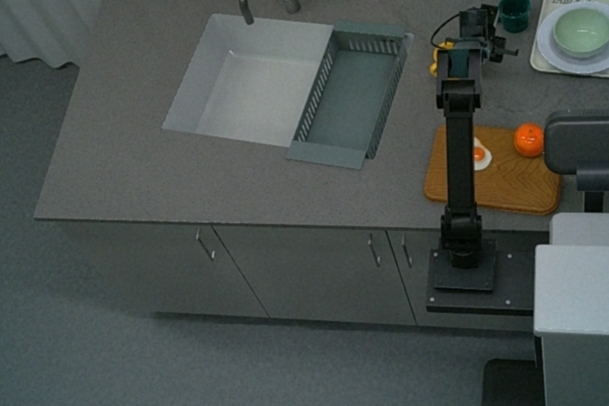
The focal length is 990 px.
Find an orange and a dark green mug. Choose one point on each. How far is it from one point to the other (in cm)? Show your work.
Orange: pixel (523, 142), depth ≈ 226.7 cm
Dark green mug: pixel (510, 17), depth ≈ 247.0 cm
Gap in the image plane ≈ 32.0 cm
Depth gap = 247.0 - 226.7 = 20.3 cm
Straight-line distance = √(gap in the image plane² + depth gap²) = √(32.0² + 20.3²) = 37.9 cm
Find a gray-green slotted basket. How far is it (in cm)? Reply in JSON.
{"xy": [371, 93], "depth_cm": 264.1}
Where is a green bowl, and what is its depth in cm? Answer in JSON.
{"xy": [582, 34], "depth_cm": 246.2}
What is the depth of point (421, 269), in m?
2.562
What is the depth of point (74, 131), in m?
2.710
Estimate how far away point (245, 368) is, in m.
3.055
